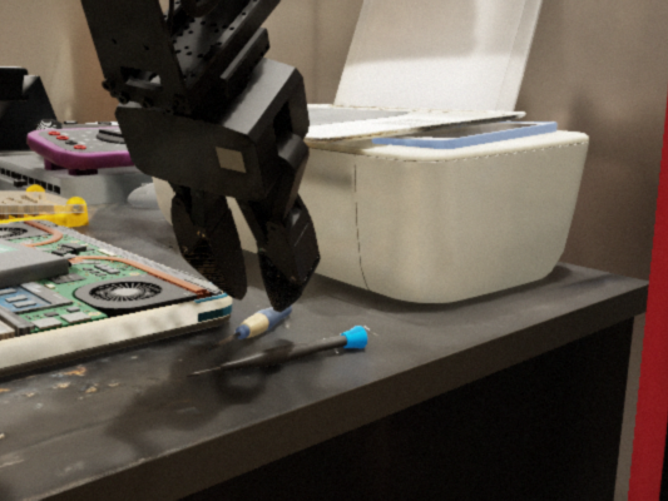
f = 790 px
The estimated distance from point (251, 5) to the white vented panel at (349, 129) is 301 mm.
Taking depth into account, point (50, 405) and point (369, 120) are 431 mm apart.
The z-distance from the camera to the blue capped black screwdriver at (280, 356) is 463 mm.
Along the camera's viewing axis, the white vented panel at (349, 129) is 666 mm out.
From the lens, point (567, 148) is about 623 mm away.
Along the camera's viewing axis, point (50, 405) is 404 mm out.
Between point (182, 263) and point (275, 143), the lens is nearest to point (275, 143).
